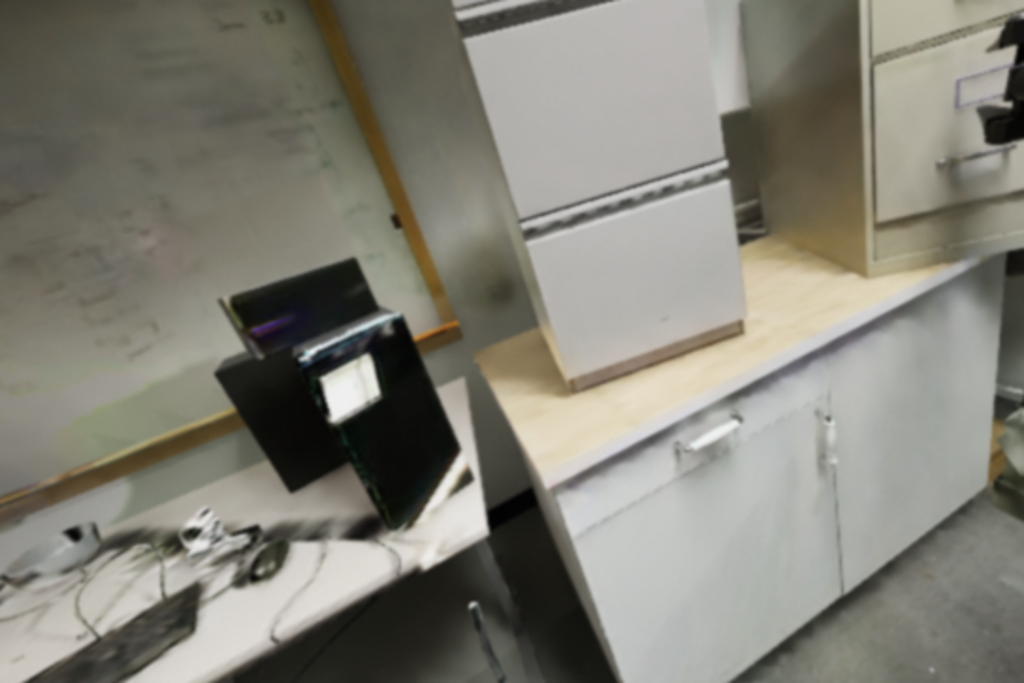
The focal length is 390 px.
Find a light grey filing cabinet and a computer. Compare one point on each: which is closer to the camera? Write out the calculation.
Light grey filing cabinet: pixel (590, 149), depth ~ 63.5 cm
Computer: pixel (364, 382), depth ~ 70.7 cm
Depths: 63.5 < 70.7
Closer to the camera: light grey filing cabinet
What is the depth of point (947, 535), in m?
1.168
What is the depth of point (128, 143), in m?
1.016
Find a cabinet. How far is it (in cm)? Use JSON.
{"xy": [752, 416], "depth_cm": 74.1}
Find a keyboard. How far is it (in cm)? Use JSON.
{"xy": [106, 655], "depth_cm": 68.2}
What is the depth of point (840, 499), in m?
0.906
